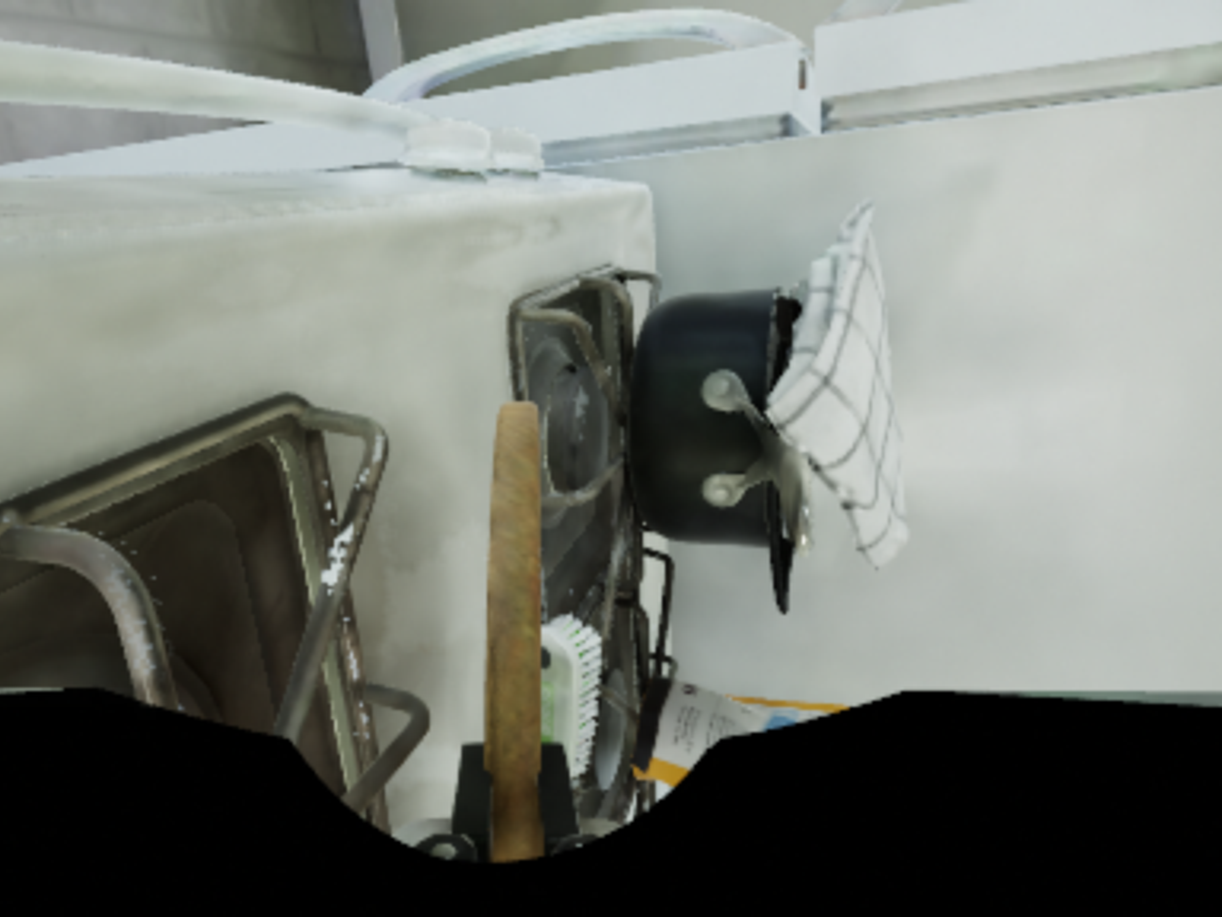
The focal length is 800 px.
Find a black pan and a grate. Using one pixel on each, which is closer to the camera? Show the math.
Black pan: at (730, 456), depth ~ 44.9 cm
Grate: at (151, 654), depth ~ 15.8 cm
Comparison: 15.8 < 44.9
Closer to the camera: grate
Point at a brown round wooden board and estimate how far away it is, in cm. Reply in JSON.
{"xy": [510, 775], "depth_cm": 16.7}
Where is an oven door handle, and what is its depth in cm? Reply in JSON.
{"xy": [7, 74], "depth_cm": 29.7}
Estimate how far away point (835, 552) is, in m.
0.708
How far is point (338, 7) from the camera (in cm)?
178.8
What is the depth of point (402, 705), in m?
0.277
